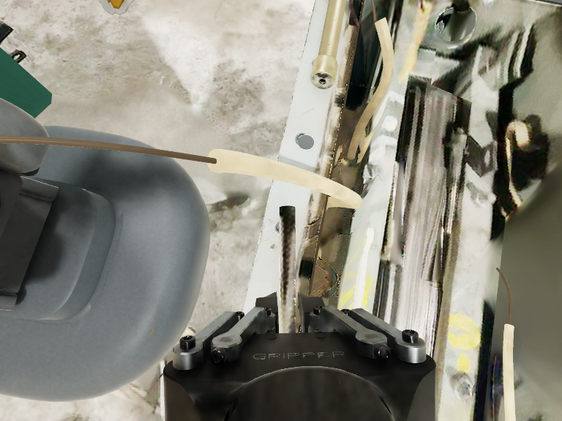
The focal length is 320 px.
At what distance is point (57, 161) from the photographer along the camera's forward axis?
0.68 metres

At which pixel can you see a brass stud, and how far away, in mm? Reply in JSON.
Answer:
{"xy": [324, 65], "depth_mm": 279}

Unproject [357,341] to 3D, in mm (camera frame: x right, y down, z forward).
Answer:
(27, 47, 115)

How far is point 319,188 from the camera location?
21.0 centimetres

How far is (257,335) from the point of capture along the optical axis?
13.3cm

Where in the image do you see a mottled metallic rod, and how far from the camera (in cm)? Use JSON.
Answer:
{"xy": [286, 262], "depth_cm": 22.4}

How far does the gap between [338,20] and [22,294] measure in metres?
0.62

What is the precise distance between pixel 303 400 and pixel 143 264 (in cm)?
62.5

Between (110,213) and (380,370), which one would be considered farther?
(110,213)

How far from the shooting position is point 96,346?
593 millimetres

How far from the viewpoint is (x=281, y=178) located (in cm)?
18.0

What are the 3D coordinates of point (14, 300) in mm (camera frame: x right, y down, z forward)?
(-417, 140, 505)

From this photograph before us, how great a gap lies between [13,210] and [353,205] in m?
0.55

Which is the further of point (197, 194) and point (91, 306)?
point (197, 194)

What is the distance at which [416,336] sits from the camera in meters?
0.11

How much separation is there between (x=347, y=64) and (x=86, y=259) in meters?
0.53

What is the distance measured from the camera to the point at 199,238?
27.93 inches

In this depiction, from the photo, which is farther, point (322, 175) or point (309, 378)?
point (322, 175)

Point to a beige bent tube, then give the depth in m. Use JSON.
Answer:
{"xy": [330, 188], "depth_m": 0.218}

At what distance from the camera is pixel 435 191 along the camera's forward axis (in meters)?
0.36
